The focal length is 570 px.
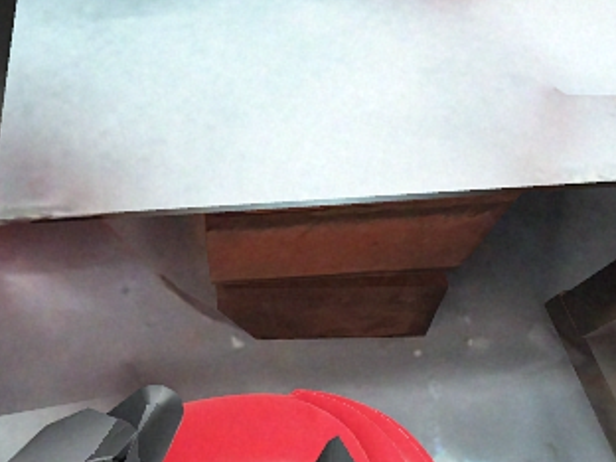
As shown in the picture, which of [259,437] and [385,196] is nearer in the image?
[259,437]

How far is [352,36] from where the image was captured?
252 mm

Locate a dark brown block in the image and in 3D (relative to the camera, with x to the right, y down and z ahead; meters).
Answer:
(411, 308), at (0.047, 0.036, 0.294)

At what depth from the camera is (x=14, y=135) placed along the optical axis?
20.9cm

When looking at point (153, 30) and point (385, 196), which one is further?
point (153, 30)

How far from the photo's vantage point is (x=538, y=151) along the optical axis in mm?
236

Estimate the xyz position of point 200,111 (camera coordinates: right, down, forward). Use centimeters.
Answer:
(-4.4, -4.9, 22.5)

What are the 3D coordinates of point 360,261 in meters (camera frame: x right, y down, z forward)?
(0.021, 0.012, 0.264)

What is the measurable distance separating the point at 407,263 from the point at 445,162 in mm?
60

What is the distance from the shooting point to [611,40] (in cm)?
26.8

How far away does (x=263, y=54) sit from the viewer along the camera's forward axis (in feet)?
0.794

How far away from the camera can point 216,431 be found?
0.146 metres

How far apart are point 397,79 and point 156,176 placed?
10.9cm

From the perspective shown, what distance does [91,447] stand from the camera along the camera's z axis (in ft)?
0.266

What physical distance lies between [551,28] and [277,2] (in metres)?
0.122

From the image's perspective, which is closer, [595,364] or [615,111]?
[615,111]

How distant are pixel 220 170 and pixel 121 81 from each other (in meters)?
0.060

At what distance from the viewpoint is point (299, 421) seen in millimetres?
158
